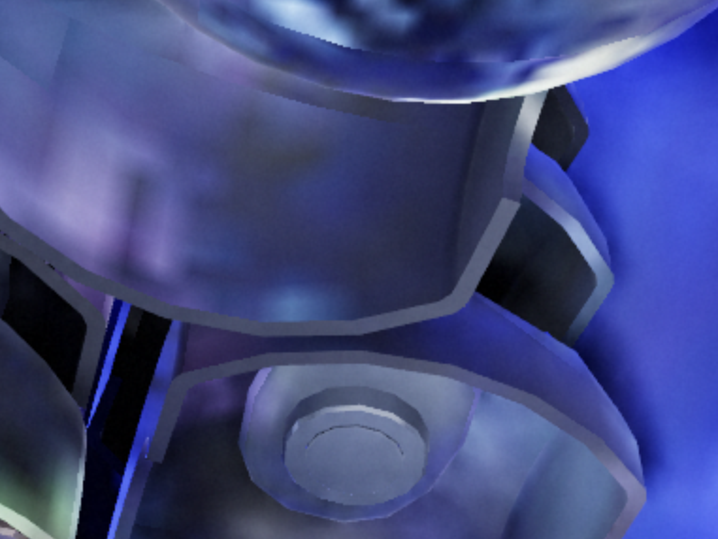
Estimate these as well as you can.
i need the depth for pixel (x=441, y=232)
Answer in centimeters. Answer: 19 centimeters.
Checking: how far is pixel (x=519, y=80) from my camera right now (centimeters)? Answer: I'd estimate 14 centimeters.
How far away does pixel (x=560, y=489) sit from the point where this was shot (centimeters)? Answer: It's 23 centimeters away.
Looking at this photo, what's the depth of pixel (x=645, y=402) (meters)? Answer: Roughly 0.24 meters.
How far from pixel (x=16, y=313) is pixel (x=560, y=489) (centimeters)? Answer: 8 centimeters or so.
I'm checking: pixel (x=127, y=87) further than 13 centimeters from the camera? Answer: yes
